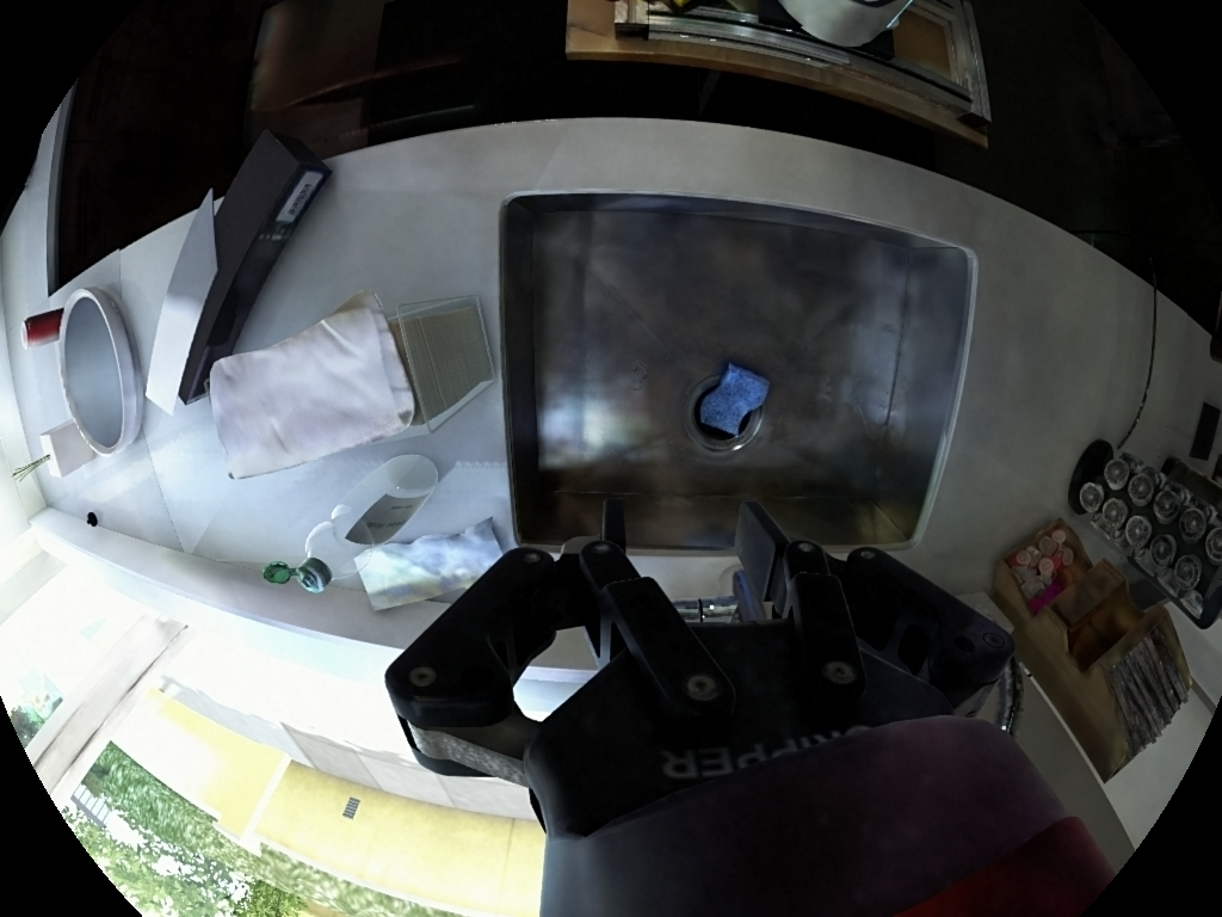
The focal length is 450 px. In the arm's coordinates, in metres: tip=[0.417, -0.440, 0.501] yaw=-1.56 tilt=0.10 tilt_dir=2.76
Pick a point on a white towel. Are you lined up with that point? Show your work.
White towel: pixel (265, 394)
Going straight down, the gripper lands at: (639, 342)
Error right in the picture ~ -0.317 m
Error up in the picture ~ 0.011 m, ignoring height (the point only appears below the landing spot because of the viewpoint)
Picture right, in the arm's axes = (cos(yaw), sin(yaw)) = (cos(-1.56), sin(-1.56)) = (0.011, -1.000)
Picture up, in the arm's axes = (-sin(yaw), cos(yaw)) = (1.000, 0.011)
Move = error right * picture right + error up * picture up = -0.317 * (0.011, -1.000) + 0.011 * (1.000, 0.011) = (0.008, 0.317) m
New position = tip + move = (0.417, -0.440) + (0.008, 0.317) = (0.425, -0.123) m
Distance to move = sqrt(0.008**2 + 0.317**2) = 0.317 m
Lined up (within 0.02 m)? 0.317 >= 0.02, so no
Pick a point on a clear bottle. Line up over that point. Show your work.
Clear bottle: pixel (345, 531)
Going straight down, the gripper lands at: (639, 342)
Error right in the picture ~ -0.258 m
Error up in the picture ~ -0.112 m
Picture right, in the arm's axes = (cos(yaw), sin(yaw)) = (cos(-1.56), sin(-1.56)) = (0.011, -1.000)
Picture up, in the arm's axes = (-sin(yaw), cos(yaw)) = (1.000, 0.011)
Move = error right * picture right + error up * picture up = -0.258 * (0.011, -1.000) + (-0.112) * (1.000, 0.011) = (-0.115, 0.257) m
New position = tip + move = (0.417, -0.440) + (-0.115, 0.257) = (0.302, -0.183) m
Distance to move = sqrt((-0.115)**2 + 0.257**2) = 0.282 m
Lined up to begin with (within 0.02 m)? 0.282 >= 0.02, so no
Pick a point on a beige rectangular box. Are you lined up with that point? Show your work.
Beige rectangular box: pixel (449, 322)
Going straight down, the gripper lands at: (639, 342)
Error right in the picture ~ -0.174 m
Error up in the picture ~ 0.050 m
Picture right, in the arm's axes = (cos(yaw), sin(yaw)) = (cos(-1.56), sin(-1.56)) = (0.011, -1.000)
Picture up, in the arm's axes = (-sin(yaw), cos(yaw)) = (1.000, 0.011)
Move = error right * picture right + error up * picture up = -0.174 * (0.011, -1.000) + 0.050 * (1.000, 0.011) = (0.048, 0.175) m
New position = tip + move = (0.417, -0.440) + (0.048, 0.175) = (0.465, -0.265) m
Distance to move = sqrt(0.048**2 + 0.175**2) = 0.181 m
Lined up (within 0.02 m)? 0.181 >= 0.02, so no
